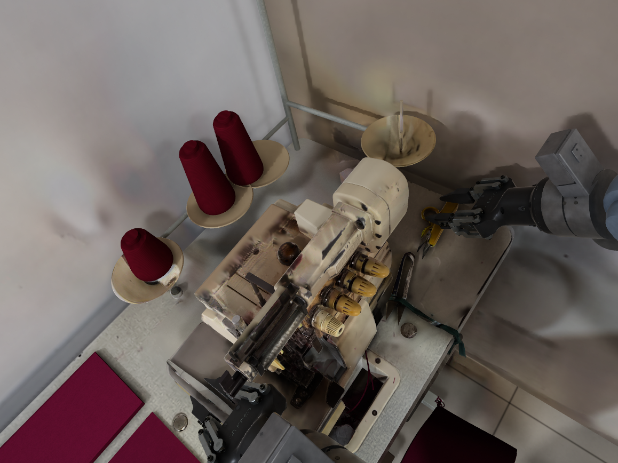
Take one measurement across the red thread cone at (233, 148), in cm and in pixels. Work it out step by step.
Physical size ≈ 5.0 cm
Edges: (221, 155), (251, 140)
Size in the image = √((251 - 221)² + (155 - 140)²) = 34 px
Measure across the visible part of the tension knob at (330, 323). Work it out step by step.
Physical size ≈ 3.3 cm
Edges: (315, 316), (343, 330)
Size in the image = √((343 - 315)² + (330 - 316)²) = 31 px
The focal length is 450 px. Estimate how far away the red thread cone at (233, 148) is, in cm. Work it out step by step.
Depth = focal length · physical size / size in the image = 450 · 5.0 / 34 = 66.2 cm
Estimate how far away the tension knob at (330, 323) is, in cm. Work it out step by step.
Depth = focal length · physical size / size in the image = 450 · 3.3 / 31 = 47.9 cm
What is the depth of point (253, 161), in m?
0.687
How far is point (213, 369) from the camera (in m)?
0.544
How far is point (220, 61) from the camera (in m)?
0.742
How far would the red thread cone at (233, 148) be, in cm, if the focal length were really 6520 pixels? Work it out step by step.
Depth = focal length · physical size / size in the image = 6520 · 5.0 / 34 = 958.8 cm
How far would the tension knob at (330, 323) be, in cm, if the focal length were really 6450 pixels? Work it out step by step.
Depth = focal length · physical size / size in the image = 6450 · 3.3 / 31 = 686.6 cm
